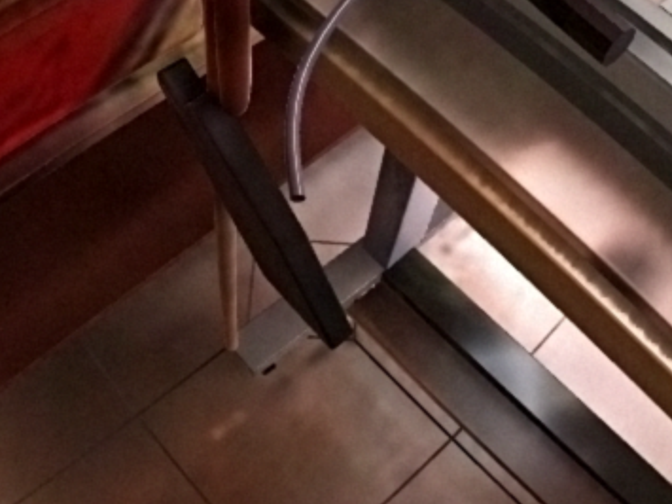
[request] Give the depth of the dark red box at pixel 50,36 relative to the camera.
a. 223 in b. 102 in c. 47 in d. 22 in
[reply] d
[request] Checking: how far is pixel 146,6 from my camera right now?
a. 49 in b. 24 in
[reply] b
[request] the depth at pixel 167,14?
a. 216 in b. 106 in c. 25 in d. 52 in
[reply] c
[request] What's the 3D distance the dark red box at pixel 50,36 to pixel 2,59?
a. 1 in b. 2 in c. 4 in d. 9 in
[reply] b
